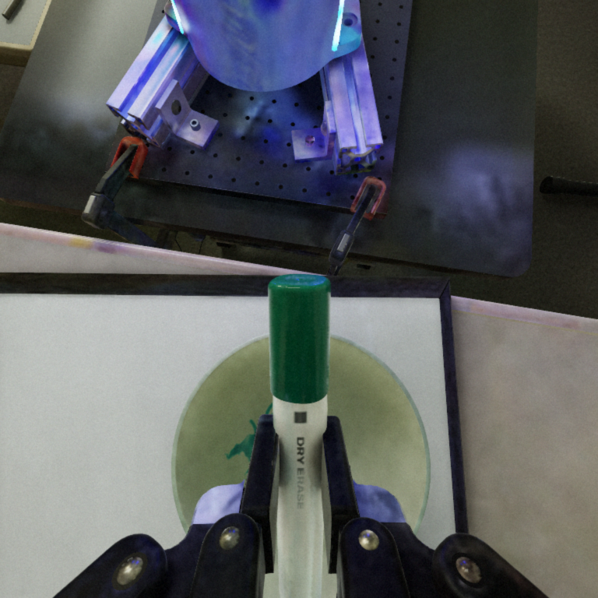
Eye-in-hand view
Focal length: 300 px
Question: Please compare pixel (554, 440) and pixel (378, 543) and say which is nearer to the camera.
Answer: pixel (378, 543)

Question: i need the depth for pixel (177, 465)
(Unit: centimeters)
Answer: 17.3

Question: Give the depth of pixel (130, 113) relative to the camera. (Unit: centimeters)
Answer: 27.7

